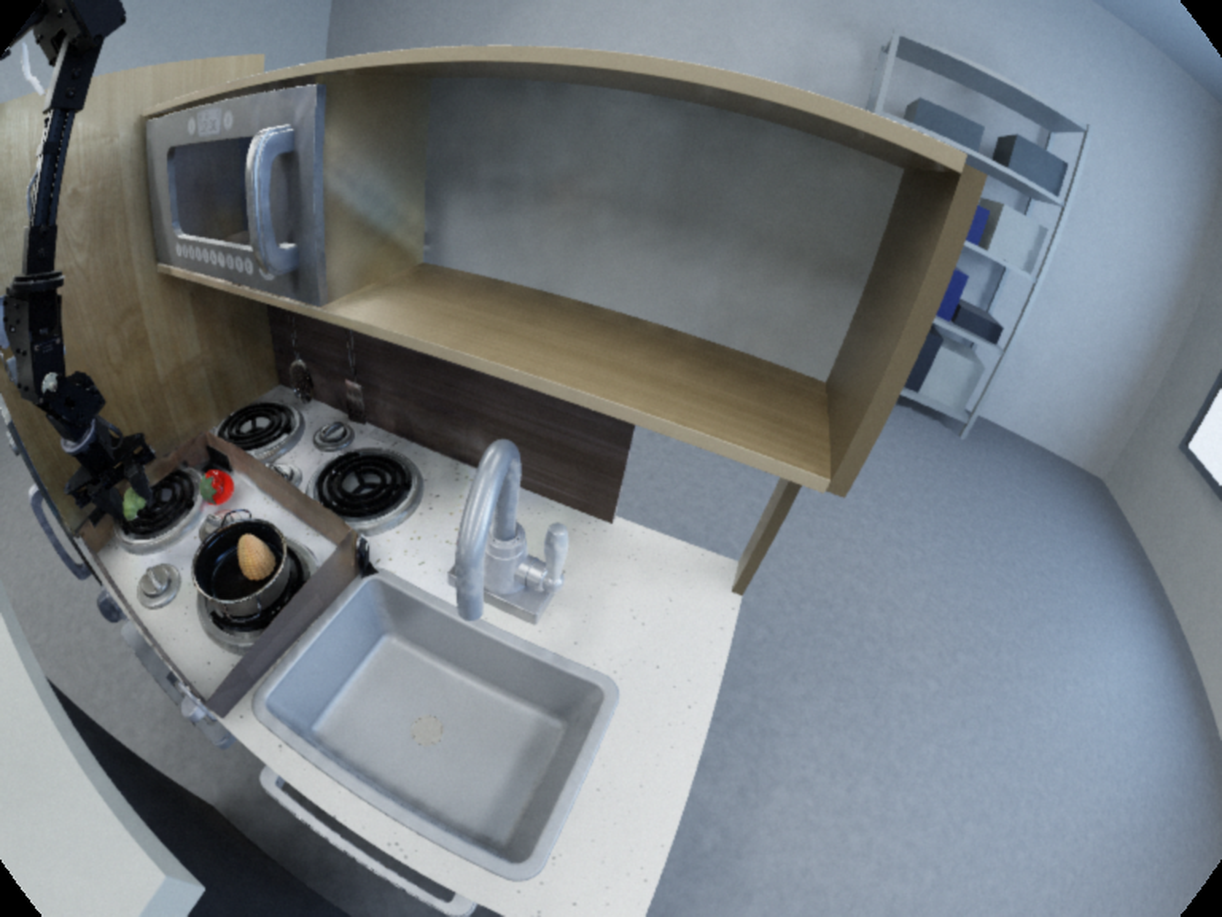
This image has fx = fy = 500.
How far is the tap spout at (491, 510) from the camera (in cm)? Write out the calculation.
Physical size: about 12.0 cm
Edge pixels: (464, 620), (509, 441)
Size in pixels = sqrt((509 - 464)^2 + (620 - 441)^2) = 185 px
Depth = focal length * physical size / size in pixels = 500 * 12.0 / 185 = 32.4 cm
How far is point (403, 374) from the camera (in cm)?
52.5
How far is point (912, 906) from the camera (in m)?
0.604
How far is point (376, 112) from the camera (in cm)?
28.3
